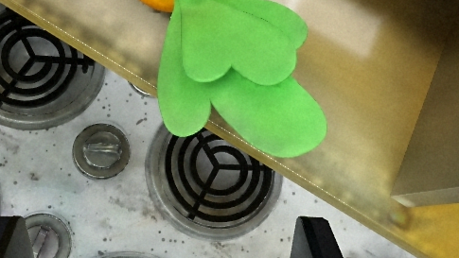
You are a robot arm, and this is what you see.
Before I do anything, I need to know how wide the hob knob at (107,150) is. Use inches.
1.4
